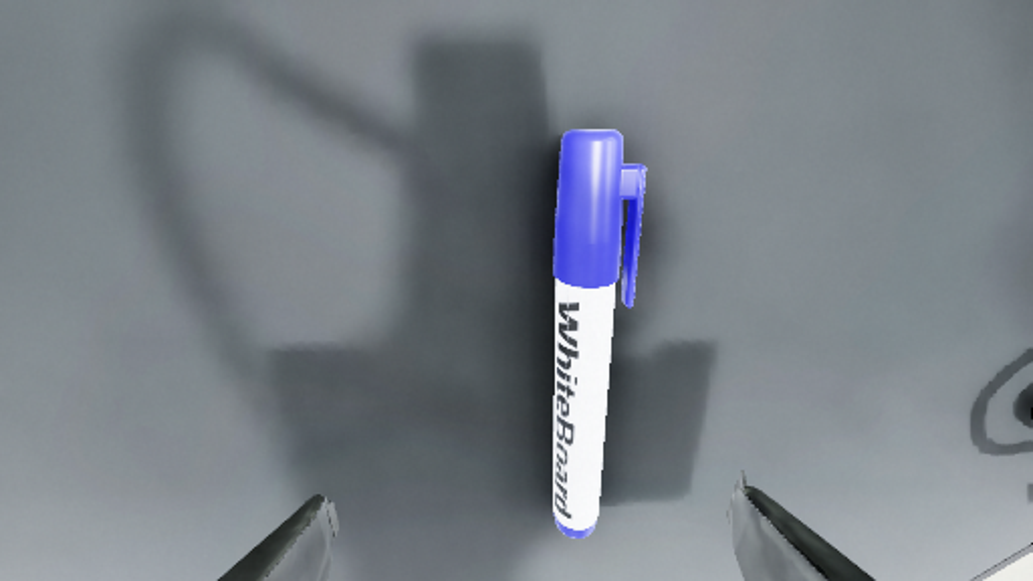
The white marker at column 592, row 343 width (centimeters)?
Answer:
1.5
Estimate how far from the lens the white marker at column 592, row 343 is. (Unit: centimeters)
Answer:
10.8
